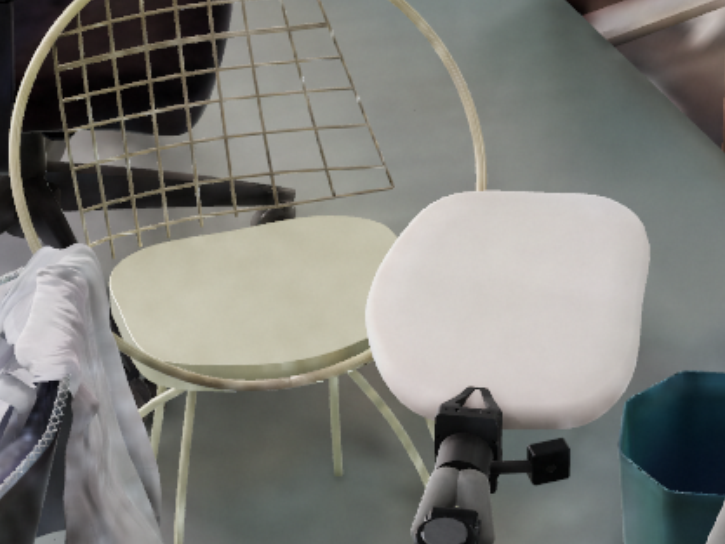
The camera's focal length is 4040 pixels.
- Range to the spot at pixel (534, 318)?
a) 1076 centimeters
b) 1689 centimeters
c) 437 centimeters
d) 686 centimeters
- c
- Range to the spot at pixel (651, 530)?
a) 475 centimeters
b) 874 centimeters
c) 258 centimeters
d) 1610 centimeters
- a
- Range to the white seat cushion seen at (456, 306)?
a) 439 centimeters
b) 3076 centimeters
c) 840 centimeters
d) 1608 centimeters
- a
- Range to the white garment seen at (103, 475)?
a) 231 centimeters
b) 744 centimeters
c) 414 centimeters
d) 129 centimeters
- c
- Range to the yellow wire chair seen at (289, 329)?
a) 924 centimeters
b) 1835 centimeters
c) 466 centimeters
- c
